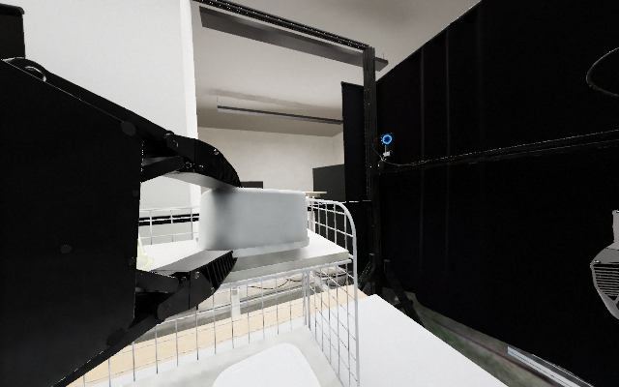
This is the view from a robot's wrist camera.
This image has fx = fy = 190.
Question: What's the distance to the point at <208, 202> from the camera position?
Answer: 6.7 inches.

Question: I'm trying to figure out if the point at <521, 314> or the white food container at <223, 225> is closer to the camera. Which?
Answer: The white food container at <223, 225>.

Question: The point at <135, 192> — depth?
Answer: 2.7 inches.

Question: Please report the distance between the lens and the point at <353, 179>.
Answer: 55.8 inches.

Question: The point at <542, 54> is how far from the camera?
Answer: 26.3 inches.

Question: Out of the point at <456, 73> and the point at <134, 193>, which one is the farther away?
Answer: The point at <456, 73>.

